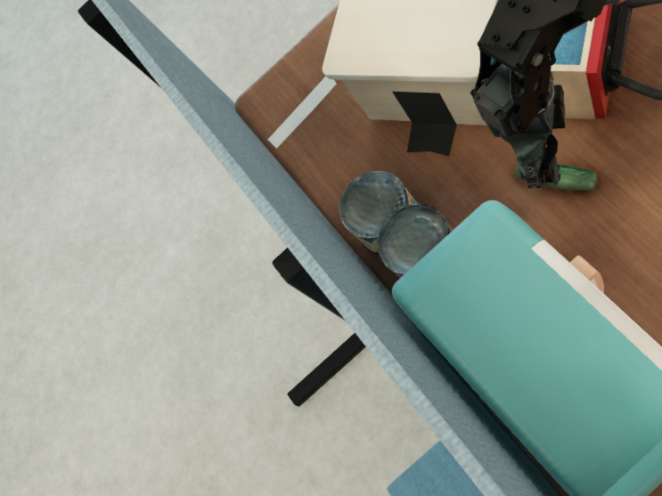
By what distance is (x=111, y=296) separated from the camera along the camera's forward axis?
1733 mm

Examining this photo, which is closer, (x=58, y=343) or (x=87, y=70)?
(x=58, y=343)

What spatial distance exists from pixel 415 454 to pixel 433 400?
99.0 centimetres

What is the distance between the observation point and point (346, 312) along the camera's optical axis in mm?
451

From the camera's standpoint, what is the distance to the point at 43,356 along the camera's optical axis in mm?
1751

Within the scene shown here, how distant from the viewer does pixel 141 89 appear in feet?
6.209

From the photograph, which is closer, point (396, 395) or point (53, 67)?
point (396, 395)

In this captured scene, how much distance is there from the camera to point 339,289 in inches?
18.01

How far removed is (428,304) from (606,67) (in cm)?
28.2

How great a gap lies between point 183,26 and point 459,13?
1.325 meters

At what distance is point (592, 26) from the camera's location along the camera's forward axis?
67.0 cm

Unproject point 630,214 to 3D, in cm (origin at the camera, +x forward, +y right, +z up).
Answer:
(69.3, 25.9, 2.9)

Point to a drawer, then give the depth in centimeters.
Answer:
(600, 67), 67.3 centimeters

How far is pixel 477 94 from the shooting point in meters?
0.572

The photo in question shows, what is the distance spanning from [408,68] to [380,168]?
5.02 inches

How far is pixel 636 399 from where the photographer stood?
0.502m

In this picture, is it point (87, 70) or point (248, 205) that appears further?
point (87, 70)

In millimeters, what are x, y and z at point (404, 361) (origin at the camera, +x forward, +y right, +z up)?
(455, 42, -64)

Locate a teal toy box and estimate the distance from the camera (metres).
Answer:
(579, 388), 0.517 metres
